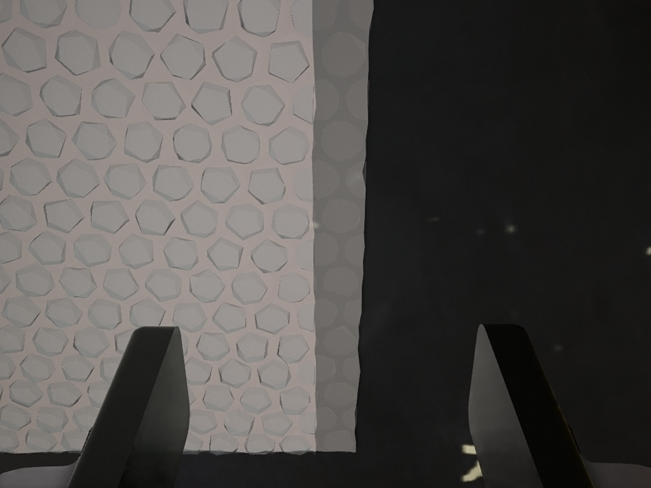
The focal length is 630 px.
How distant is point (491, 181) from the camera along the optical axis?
0.162 metres

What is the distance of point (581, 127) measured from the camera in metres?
0.155

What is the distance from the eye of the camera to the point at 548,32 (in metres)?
0.143

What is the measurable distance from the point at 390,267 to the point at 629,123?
0.070 m

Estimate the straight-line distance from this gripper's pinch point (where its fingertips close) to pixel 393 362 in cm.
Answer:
8.7

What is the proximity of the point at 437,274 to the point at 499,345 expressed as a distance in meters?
0.082

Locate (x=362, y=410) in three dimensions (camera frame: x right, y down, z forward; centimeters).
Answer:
(1.2, 5.3, 20.2)

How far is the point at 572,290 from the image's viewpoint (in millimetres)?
179

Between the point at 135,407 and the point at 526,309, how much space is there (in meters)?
0.129

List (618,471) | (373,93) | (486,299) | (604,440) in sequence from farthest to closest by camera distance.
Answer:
(604,440), (486,299), (373,93), (618,471)

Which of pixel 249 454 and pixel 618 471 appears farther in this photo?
pixel 249 454

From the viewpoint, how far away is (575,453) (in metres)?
0.076

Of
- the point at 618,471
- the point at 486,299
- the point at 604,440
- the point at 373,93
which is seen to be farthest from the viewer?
the point at 604,440

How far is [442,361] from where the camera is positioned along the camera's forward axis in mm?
192

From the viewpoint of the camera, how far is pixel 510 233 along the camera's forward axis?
6.67 inches

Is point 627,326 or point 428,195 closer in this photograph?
point 428,195

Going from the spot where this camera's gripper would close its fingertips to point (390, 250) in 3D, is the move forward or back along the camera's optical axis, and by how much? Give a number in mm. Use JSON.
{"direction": "forward", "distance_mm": 64}

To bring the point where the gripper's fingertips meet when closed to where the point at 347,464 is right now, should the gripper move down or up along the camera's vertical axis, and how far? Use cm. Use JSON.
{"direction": "down", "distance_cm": 5.5}

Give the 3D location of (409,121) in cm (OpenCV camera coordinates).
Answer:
(2.0, -3.0, 15.4)

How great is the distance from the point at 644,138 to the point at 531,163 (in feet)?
0.091

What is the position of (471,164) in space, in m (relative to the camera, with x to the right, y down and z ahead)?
(0.037, -0.020, 0.159)

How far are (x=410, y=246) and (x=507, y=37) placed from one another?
0.190 ft

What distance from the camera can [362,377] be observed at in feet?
0.639

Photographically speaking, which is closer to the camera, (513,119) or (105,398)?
(105,398)

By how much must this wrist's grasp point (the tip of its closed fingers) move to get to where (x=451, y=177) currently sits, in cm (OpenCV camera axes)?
(3.2, -3.7, 5.3)

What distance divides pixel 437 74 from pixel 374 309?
0.069 m

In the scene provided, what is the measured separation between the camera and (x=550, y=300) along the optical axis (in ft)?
0.592
